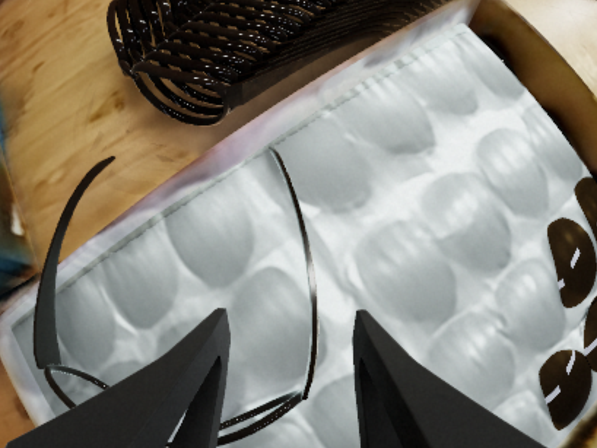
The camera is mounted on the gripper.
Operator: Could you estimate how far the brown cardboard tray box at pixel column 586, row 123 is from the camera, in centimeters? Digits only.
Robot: 18.8
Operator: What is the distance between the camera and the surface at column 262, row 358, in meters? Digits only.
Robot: 0.177
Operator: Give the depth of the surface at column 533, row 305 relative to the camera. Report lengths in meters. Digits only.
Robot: 0.179
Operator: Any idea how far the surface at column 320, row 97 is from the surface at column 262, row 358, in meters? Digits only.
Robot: 0.147
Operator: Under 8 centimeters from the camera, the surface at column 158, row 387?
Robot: Yes
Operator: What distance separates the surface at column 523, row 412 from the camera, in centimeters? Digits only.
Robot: 16.7
